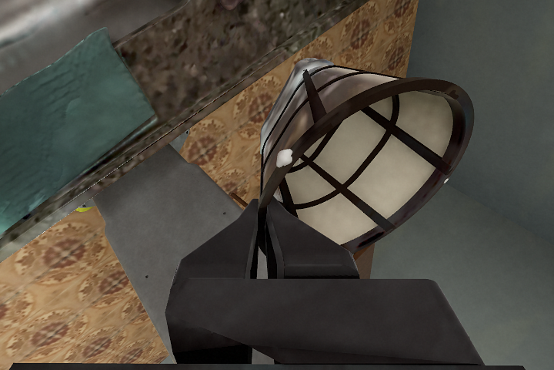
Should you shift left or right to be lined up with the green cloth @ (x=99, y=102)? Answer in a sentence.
Compared with the jaws, the green cloth @ (x=99, y=102) is off to the left.

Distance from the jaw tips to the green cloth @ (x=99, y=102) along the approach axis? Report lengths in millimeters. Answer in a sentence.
The approach-axis offset between the TCP and the green cloth @ (x=99, y=102) is 233 mm.

